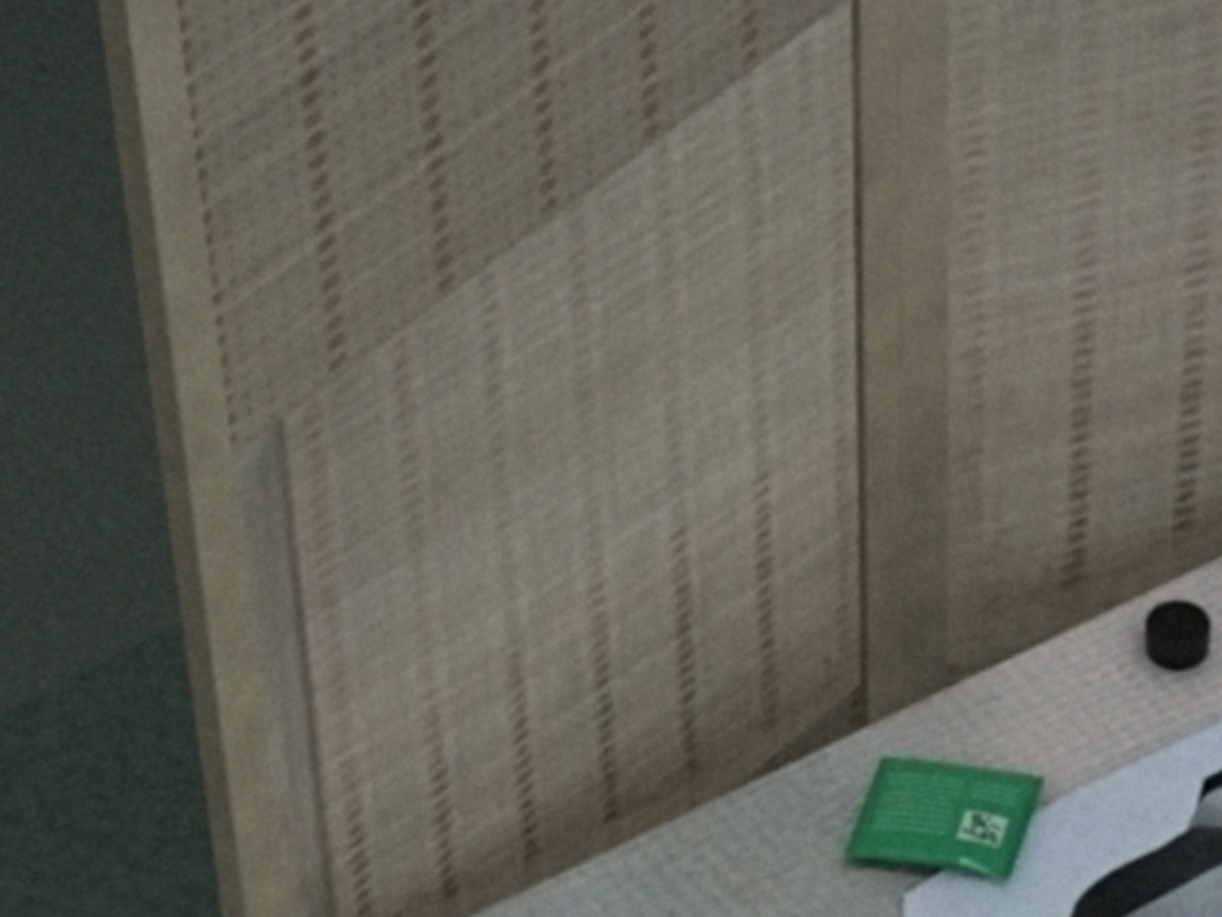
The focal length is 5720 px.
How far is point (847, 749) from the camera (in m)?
3.07
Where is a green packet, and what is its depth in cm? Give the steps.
Position in the image: (909, 799)
Opposite edges: (862, 805), (1028, 828)
Size in pixels = sqrt((1028 - 862)**2 + (828 - 805)**2) = 168 px
Physical size ~ 9.1 cm
Depth = focal length * physical size / size in pixels = 5720 * 9.1 / 168 = 309.8 cm
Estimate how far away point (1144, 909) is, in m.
2.56
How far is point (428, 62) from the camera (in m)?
2.70
